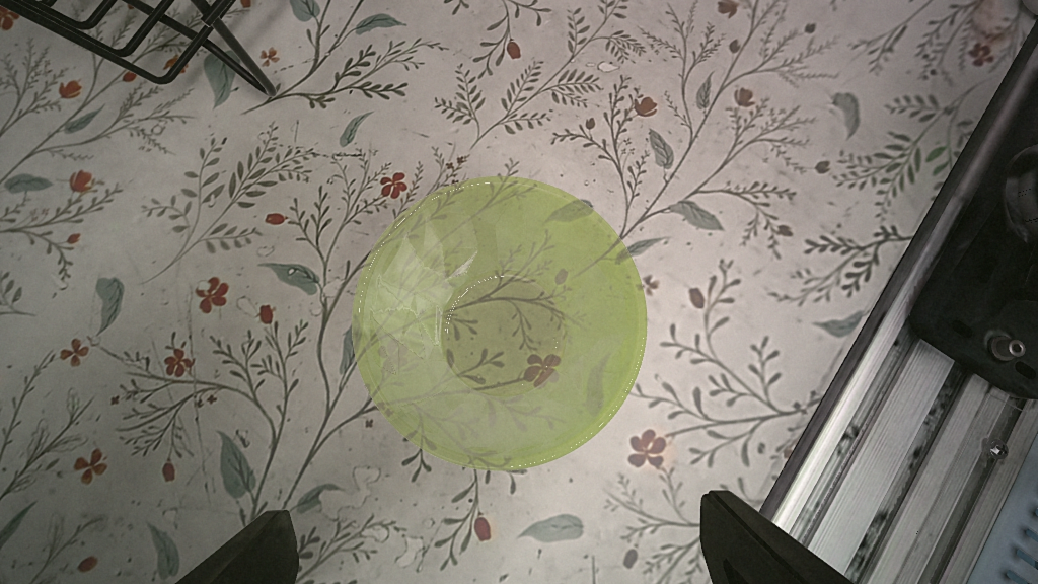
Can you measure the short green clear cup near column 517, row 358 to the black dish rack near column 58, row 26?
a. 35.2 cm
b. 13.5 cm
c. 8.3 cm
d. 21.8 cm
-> d
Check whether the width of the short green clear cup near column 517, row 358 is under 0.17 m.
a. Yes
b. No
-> a
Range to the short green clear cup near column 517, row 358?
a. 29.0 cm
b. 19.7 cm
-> b
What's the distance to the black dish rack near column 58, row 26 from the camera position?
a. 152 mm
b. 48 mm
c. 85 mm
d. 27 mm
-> a
